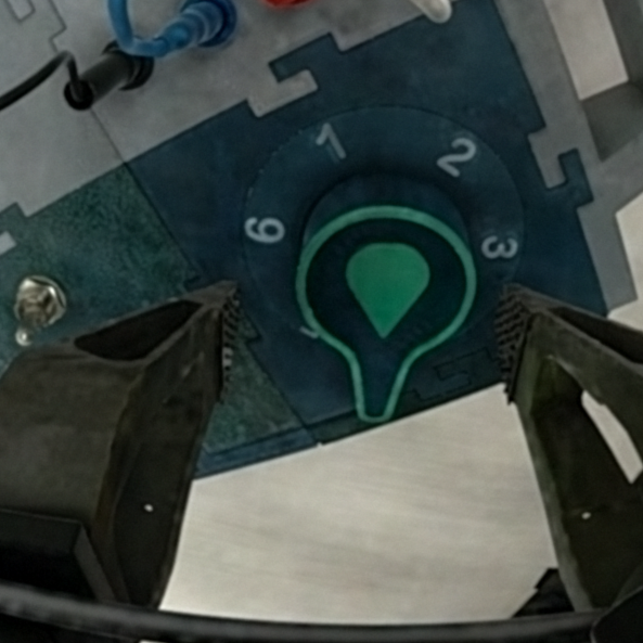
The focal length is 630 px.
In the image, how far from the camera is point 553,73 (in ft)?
0.439

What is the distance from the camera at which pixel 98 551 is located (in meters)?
0.079

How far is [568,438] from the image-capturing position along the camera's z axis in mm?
123

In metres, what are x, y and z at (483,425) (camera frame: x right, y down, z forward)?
(0.084, 0.056, 0.324)

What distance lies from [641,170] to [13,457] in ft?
0.501

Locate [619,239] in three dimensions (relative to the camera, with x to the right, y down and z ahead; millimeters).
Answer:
(81, -21, 159)

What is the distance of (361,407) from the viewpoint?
0.169m

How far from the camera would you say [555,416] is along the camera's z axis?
0.127m

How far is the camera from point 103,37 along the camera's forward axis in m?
0.135

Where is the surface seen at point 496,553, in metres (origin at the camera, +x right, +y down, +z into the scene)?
(0.113, 0.158, 0.396)

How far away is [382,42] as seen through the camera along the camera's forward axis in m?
0.133

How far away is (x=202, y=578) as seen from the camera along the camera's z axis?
43.0cm

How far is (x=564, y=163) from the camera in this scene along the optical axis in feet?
0.483

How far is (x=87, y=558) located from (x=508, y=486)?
0.317 metres

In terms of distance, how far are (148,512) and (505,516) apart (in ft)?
1.002

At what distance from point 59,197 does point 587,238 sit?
0.473 feet

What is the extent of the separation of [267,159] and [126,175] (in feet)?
0.125
